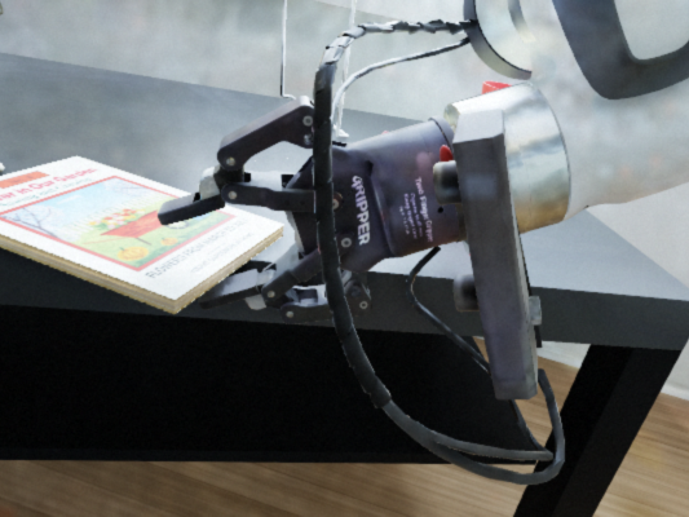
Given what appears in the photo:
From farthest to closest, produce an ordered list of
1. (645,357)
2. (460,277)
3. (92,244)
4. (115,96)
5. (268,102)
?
1. (268,102)
2. (115,96)
3. (645,357)
4. (92,244)
5. (460,277)

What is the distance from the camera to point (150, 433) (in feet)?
1.735

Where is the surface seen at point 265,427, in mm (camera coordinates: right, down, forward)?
(-79, 169, 560)

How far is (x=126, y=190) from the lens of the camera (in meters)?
0.421

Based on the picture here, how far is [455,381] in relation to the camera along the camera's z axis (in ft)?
2.230

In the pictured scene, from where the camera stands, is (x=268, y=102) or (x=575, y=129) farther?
(x=268, y=102)

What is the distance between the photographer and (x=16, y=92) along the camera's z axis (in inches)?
24.89

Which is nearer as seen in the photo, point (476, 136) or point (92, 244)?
point (476, 136)

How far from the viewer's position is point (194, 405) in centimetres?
57.1

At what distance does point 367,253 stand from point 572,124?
137 millimetres

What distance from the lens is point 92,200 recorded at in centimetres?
39.5

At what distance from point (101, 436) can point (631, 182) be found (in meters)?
0.483

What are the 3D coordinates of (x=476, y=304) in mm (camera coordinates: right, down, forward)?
(67, 23, 279)

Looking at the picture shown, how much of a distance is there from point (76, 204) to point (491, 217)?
0.940 feet

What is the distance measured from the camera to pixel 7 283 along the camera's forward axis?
1.198 feet

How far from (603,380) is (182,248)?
0.388 metres

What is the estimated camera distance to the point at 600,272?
0.472 meters

